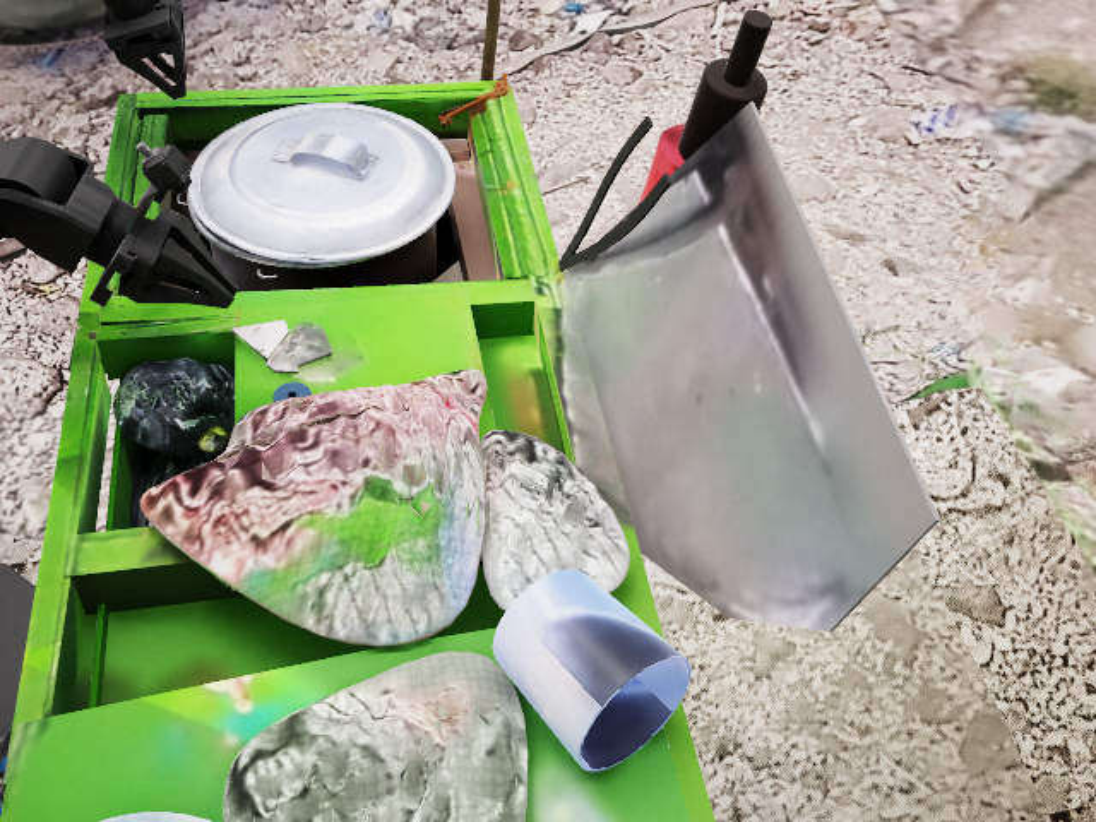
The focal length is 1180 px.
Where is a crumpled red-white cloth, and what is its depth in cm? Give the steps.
Pixel: (329, 504)
Edge pixels: (178, 549), (484, 498)
Apparent span = √((484 − 178)² + (549 − 498)²) = 310 px
Real span ≈ 22.5 cm
Distance from the camera = focal length × real span / apparent span = 1180 × 22.5 / 310 = 85.6 cm
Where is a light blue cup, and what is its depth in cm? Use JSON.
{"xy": [589, 682], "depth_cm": 72.1}
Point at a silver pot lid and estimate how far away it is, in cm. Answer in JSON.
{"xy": [331, 161], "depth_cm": 119.1}
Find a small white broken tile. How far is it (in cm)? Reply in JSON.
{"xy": [257, 336], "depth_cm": 104.4}
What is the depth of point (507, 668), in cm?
77.5
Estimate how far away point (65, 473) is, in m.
0.934
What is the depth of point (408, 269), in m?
1.217
